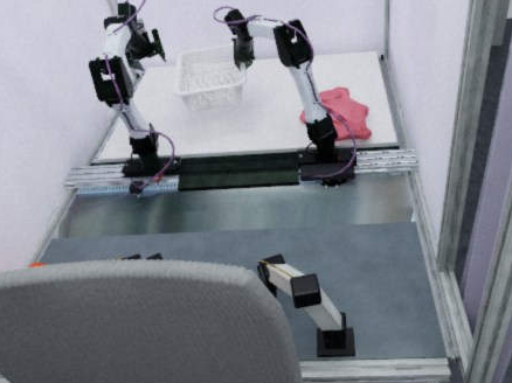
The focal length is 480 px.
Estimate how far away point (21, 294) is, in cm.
70.7
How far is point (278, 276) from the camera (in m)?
1.03
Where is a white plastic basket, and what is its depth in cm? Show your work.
Location: (186, 89)
Edges: (174, 84), (246, 72)
Apparent size = √((246 - 174)² + (84 - 72)²) = 73 px
Actual size ≈ 27.0 cm
Distance = focal length · actual size / apparent size = 480 · 27.0 / 73 = 177.5 cm
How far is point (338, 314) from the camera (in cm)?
108.9
